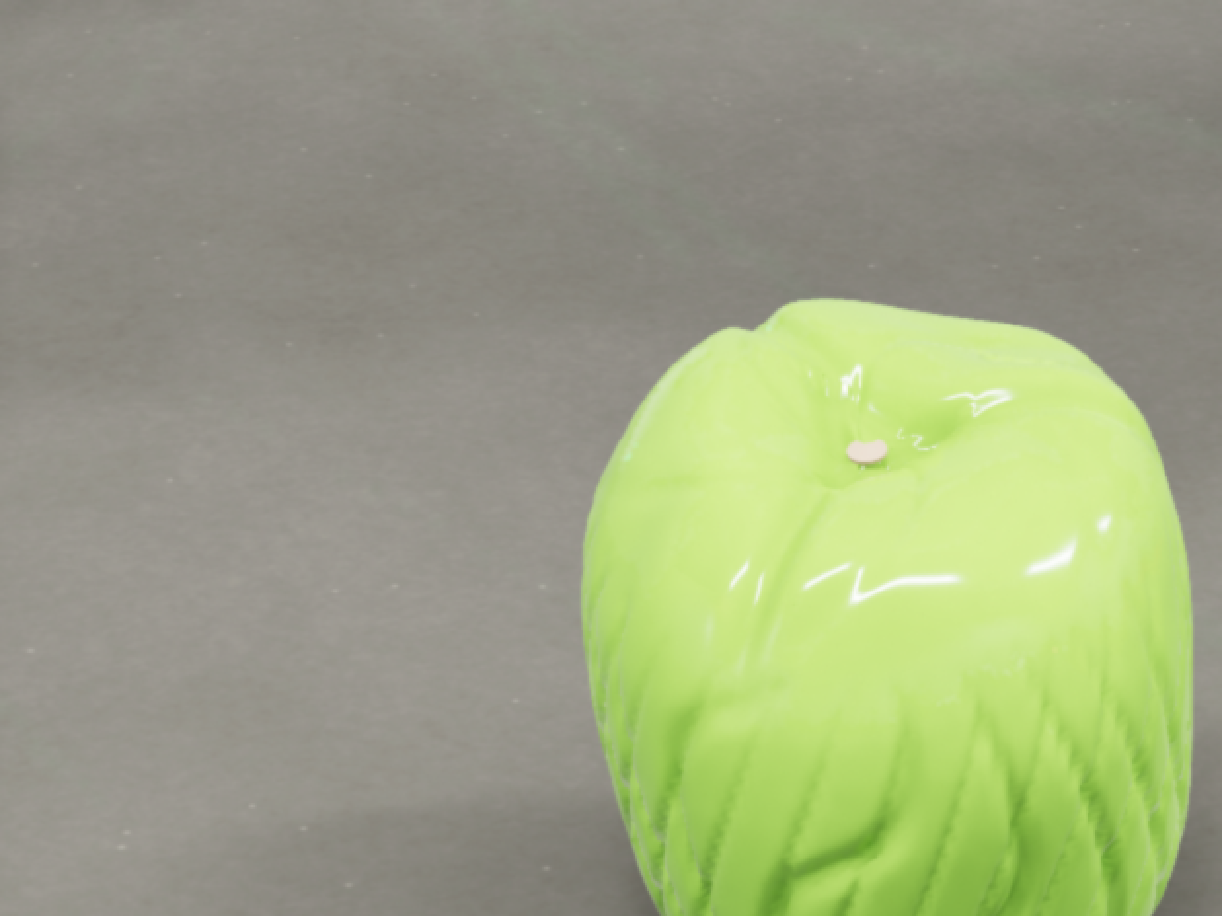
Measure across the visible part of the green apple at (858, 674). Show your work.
Real span ≈ 6.5 cm
Edge pixels: (588, 674), (1192, 674)
Span in pixels = 1192 - 588 = 604 px
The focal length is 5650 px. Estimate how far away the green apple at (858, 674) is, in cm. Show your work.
Depth = focal length · real span / span in pixels = 5650 · 6.5 / 604 = 60.8 cm
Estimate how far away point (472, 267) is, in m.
0.81
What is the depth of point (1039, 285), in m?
0.81
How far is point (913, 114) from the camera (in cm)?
86.0
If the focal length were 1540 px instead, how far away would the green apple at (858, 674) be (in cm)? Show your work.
Depth = focal length · real span / span in pixels = 1540 · 6.5 / 604 = 16.6 cm
